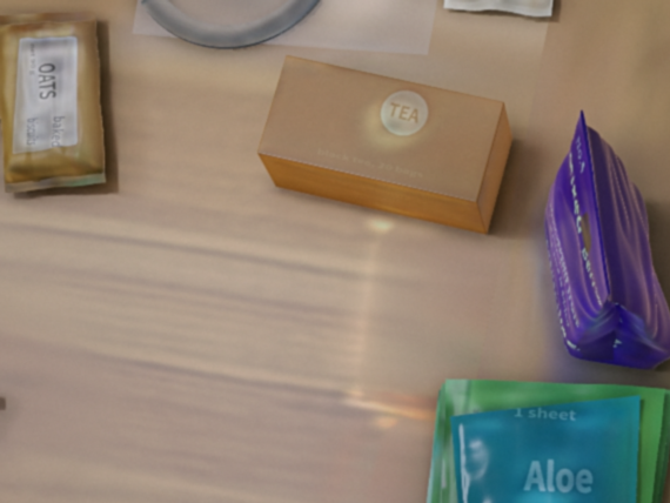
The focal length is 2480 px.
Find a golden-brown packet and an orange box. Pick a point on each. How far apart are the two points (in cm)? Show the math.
Golden-brown packet: pixel (42, 98), depth ≈ 168.6 cm
Orange box: pixel (366, 154), depth ≈ 159.9 cm
Offset in the image plane ≈ 22.4 cm
Depth offset = 168.6 - 159.9 = 8.7 cm
Straight-line distance = √(offset in the image plane² + depth offset²) = √(22.4² + 8.7²) = 24.0 cm
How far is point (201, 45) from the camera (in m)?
1.711
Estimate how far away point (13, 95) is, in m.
1.691
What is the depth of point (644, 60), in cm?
167.1
